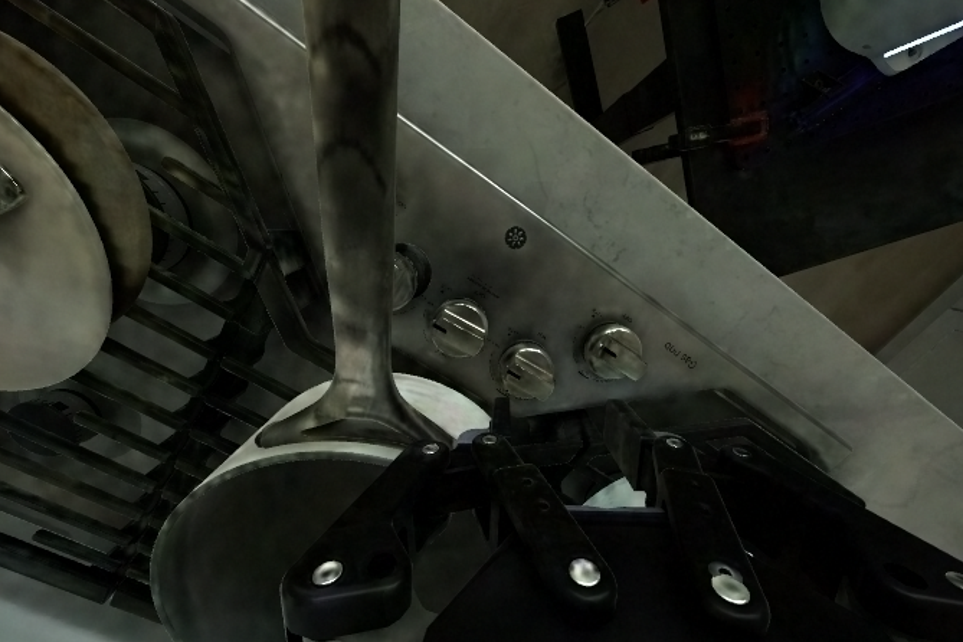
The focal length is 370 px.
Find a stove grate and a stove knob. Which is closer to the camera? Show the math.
Stove grate: at (55, 570), depth ≈ 32.4 cm
Stove knob: at (451, 320), depth ≈ 25.2 cm
Comparison: 25.2 < 32.4
Closer to the camera: stove knob
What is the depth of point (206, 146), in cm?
21.6
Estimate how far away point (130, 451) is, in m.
0.364
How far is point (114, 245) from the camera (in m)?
0.223
